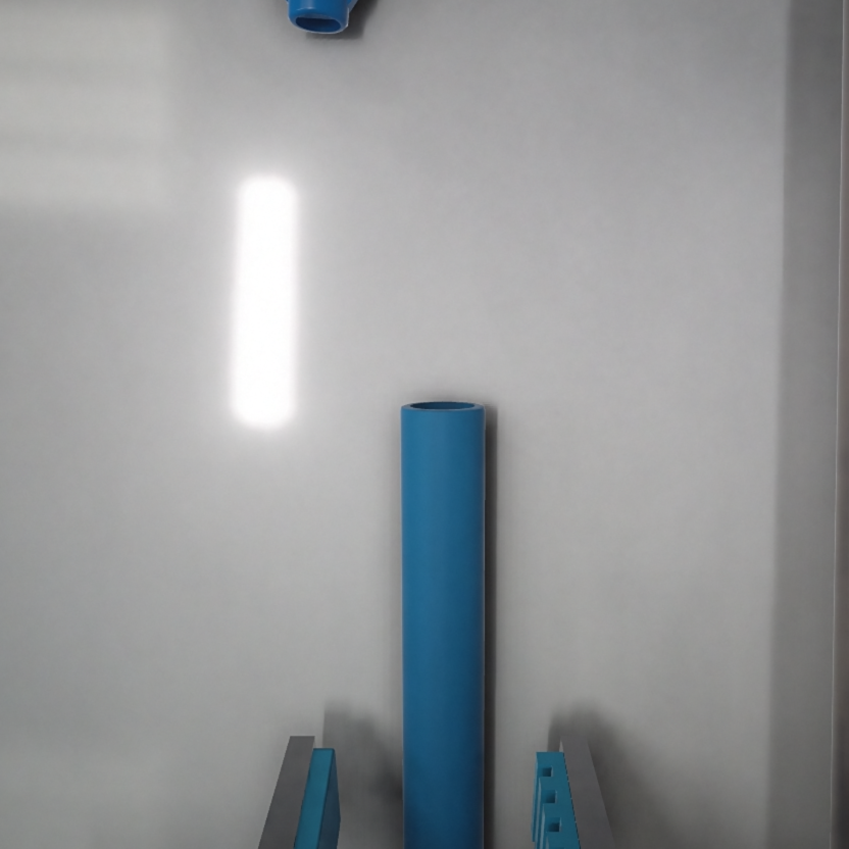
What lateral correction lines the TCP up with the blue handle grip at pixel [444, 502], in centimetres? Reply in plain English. From here, 0.1 centimeters right.
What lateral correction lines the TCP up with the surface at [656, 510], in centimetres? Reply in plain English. From here, 3.4 centimeters right.
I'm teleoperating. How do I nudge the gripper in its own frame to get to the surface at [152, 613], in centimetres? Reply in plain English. Shift 4.5 centimeters left, 1.7 centimeters up and 1.6 centimeters forward.
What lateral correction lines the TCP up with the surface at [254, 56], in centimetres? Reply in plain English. From here, 2.7 centimeters left.
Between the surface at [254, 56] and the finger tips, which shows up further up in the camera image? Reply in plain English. In the camera image, the surface at [254, 56] appears further up.
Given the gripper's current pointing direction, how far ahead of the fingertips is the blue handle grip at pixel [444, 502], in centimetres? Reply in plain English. Estimated 1.1 centimeters.
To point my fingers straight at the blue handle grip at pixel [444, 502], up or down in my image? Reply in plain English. Up, in the camera frame.
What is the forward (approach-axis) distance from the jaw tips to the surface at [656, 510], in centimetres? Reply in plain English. I'd say 2.1 centimeters.
